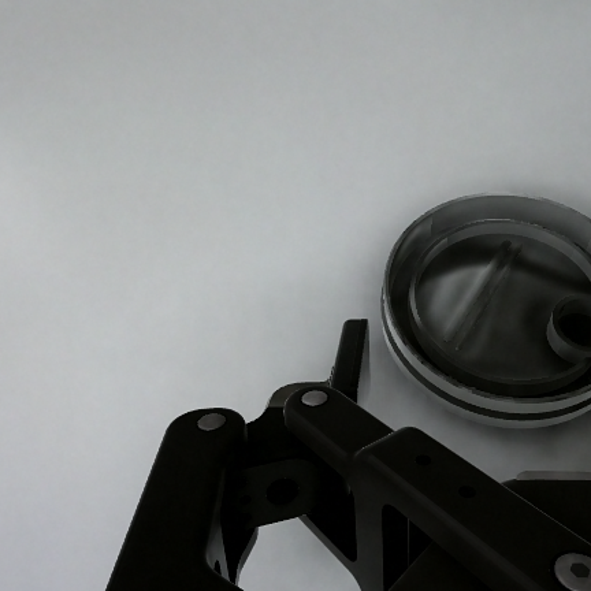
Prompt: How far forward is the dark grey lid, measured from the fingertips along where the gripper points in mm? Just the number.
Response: 27

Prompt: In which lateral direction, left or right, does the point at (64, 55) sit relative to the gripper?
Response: left

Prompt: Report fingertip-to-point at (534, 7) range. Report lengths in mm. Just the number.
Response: 217

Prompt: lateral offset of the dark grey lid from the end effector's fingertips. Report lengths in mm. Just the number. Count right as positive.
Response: -6

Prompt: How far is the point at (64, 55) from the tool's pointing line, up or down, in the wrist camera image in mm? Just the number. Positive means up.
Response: 65

